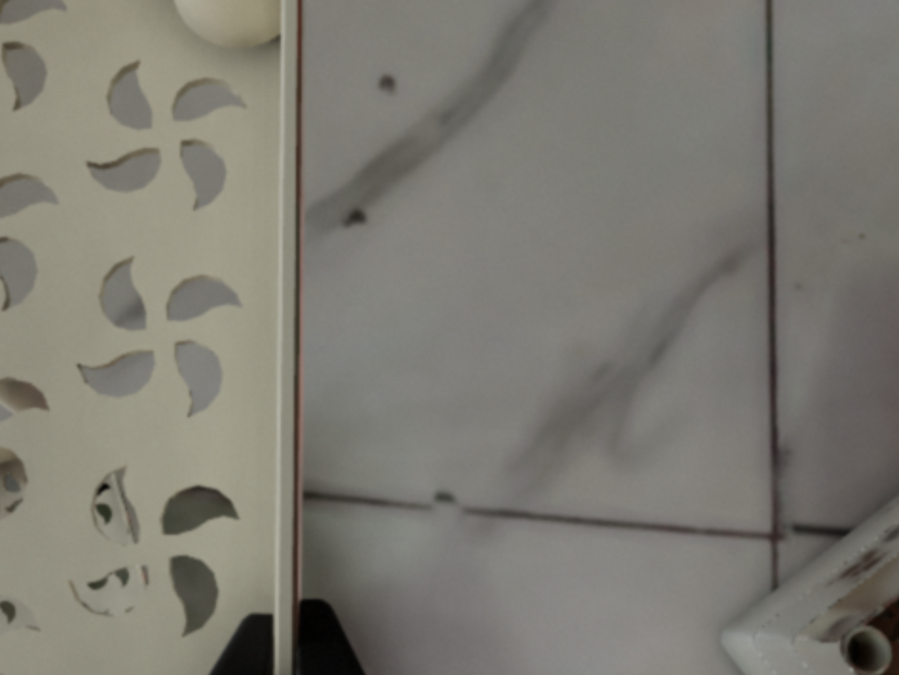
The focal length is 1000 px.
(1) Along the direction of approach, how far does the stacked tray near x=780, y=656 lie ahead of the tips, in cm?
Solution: 22.4cm or so.
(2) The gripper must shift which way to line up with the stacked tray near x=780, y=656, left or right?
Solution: Right for the stacked tray near x=780, y=656.
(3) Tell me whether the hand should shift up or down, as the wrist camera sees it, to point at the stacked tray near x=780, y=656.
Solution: Move down in the image.
